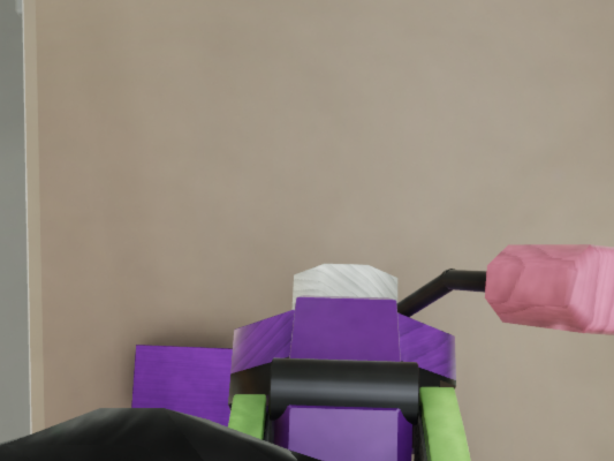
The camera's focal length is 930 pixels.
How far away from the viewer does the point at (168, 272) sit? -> Around 45.3 centimeters
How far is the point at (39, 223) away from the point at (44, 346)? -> Around 6.0 centimeters
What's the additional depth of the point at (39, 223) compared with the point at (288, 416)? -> Around 28.5 centimeters
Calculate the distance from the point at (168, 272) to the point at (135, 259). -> Around 1.7 centimeters
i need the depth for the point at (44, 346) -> Around 45.1 centimeters
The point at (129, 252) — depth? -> Around 45.5 centimeters
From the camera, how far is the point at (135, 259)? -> Around 45.5 centimeters
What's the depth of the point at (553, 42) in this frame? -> Around 46.0 centimeters
